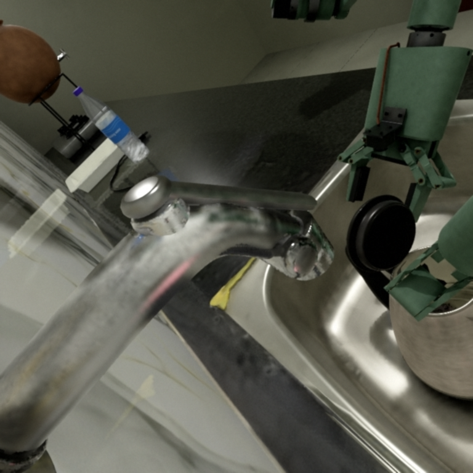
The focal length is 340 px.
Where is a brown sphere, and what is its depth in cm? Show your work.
Position in the image: (20, 68)
Opposite edges: (2, 95), (37, 34)
Size in pixels = √((37 − 2)² + (95 − 34)²) = 70 px
Physical size ≈ 30.7 cm
Depth = focal length × physical size / size in pixels = 340 × 30.7 / 70 = 149.1 cm
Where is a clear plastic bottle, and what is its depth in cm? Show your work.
Position in the image: (124, 135)
Opposite edges: (104, 133), (120, 118)
Size in pixels = √((120 − 104)² + (133 − 118)²) = 22 px
Physical size ≈ 7.5 cm
Depth = focal length × physical size / size in pixels = 340 × 7.5 / 22 = 115.9 cm
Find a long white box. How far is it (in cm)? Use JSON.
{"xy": [107, 160], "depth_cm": 134.8}
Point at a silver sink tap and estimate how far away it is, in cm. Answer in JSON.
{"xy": [153, 188], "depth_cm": 10.4}
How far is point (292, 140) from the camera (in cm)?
70.4
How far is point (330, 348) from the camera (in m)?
0.569
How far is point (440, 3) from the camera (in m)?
0.348
